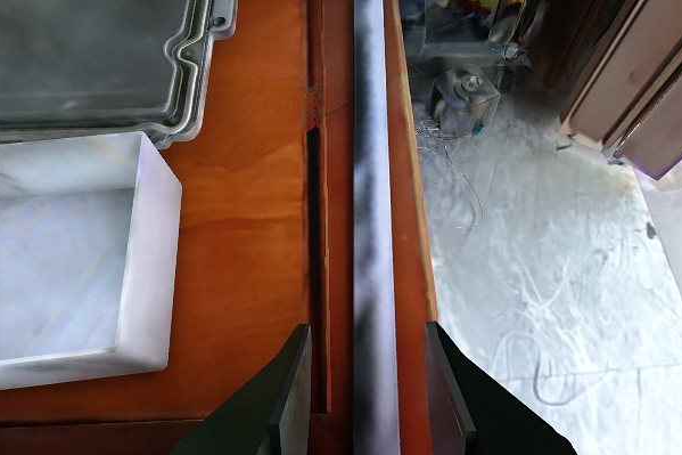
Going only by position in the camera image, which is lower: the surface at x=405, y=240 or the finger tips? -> the finger tips
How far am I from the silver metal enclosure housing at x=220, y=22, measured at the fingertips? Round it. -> 0.22 m
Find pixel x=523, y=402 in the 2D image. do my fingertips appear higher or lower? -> higher
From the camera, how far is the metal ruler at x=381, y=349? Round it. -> 0.22 m
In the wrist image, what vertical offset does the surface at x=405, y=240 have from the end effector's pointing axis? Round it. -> up 0.03 m
